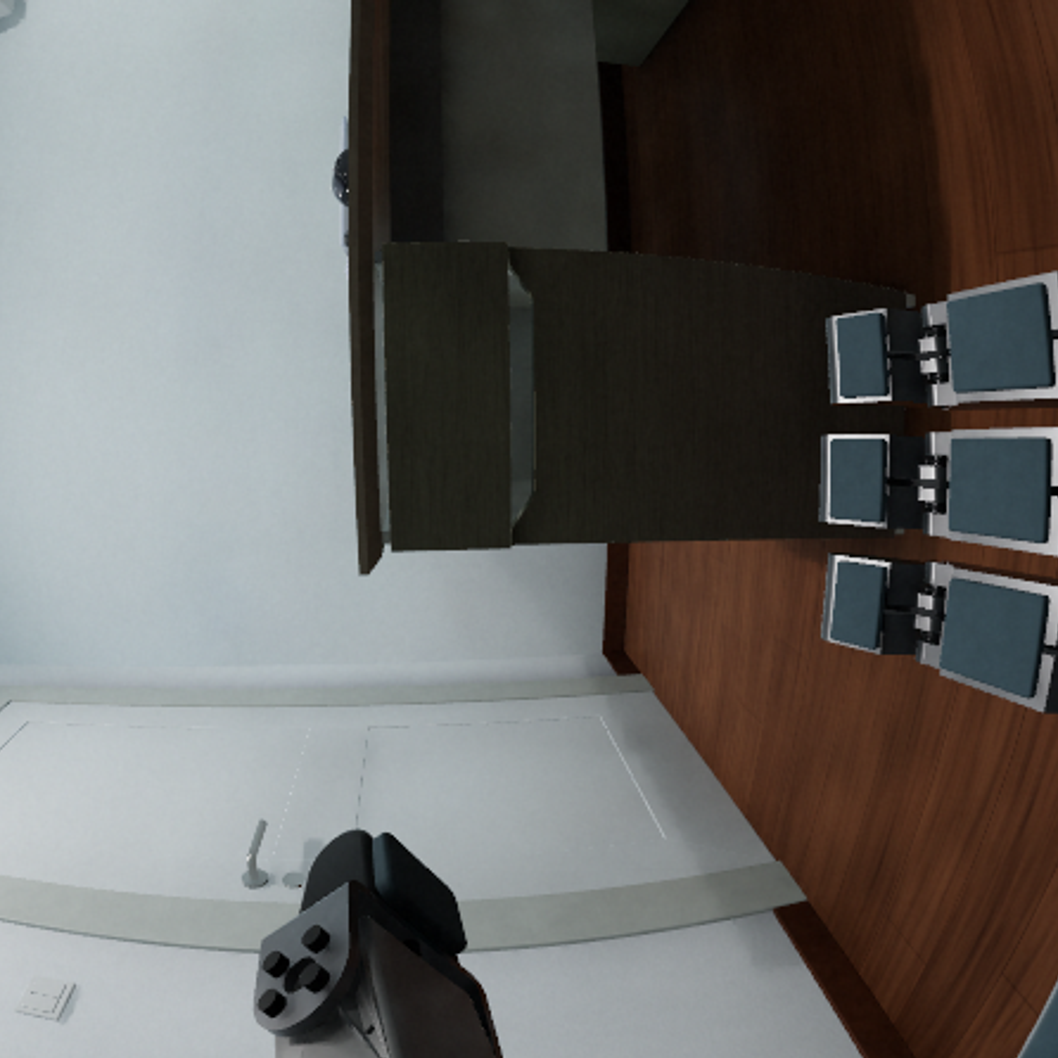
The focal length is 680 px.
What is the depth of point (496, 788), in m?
1.47
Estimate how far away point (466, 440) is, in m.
0.71
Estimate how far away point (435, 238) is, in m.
1.12
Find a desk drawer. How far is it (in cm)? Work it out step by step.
Location: (428, 375)
Opposite edges: (445, 242), (449, 550)
Apparent size = √((449 − 445)² + (550 − 242)²) = 308 px
Real size ≈ 33.1 cm
Distance from the camera = focal length × real size / apparent size = 680 × 33.1 / 308 = 73.1 cm
